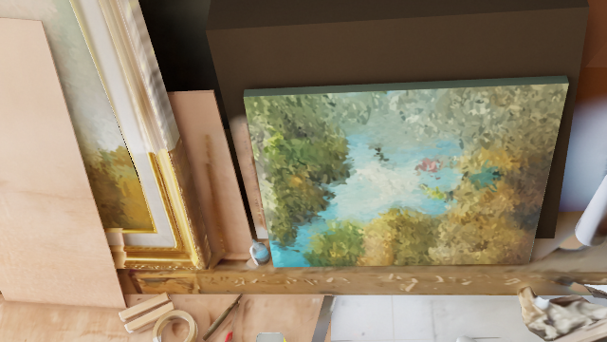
In the comparison between the dark slim tapered rod at (215, 326) and the landscape canvas painting at (396, 166), the closer to the camera is the landscape canvas painting.
The landscape canvas painting at (396, 166) lies at a distance from the wooden block at (135, 324) of about 0.74 m.
The straight-line distance between the small nozzle bottle at (261, 254) and the point at (312, 208) is 0.17 m.
